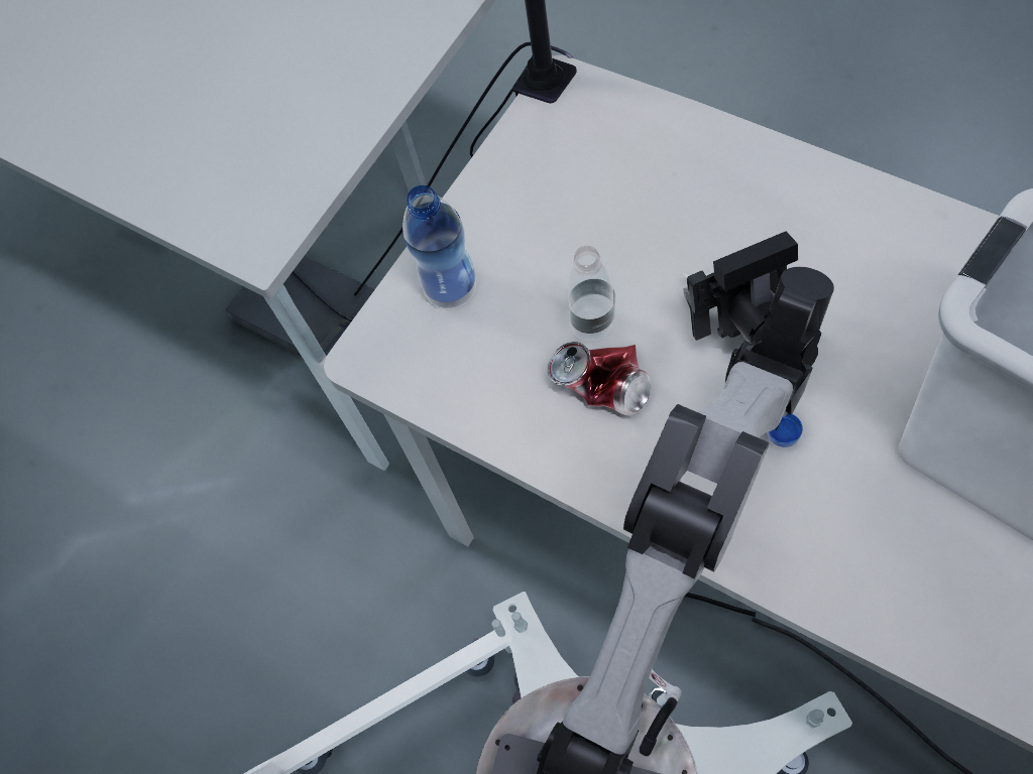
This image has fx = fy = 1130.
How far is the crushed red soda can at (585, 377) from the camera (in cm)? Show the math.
Physical span ≈ 12.4 cm
Edge pixels: (548, 375), (650, 381)
Span in pixels = √((650 − 548)² + (381 − 375)²) = 102 px
Depth = focal length × physical span / span in pixels = 1130 × 12.4 / 102 = 137.4 cm
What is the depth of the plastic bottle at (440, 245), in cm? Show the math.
Physical span ≈ 6.7 cm
Edge pixels: (412, 255), (465, 237)
Span in pixels = √((465 − 412)² + (255 − 237)²) = 56 px
Depth = focal length × physical span / span in pixels = 1130 × 6.7 / 56 = 135.2 cm
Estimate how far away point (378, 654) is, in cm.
205.4
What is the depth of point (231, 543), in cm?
217.9
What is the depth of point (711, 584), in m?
1.298
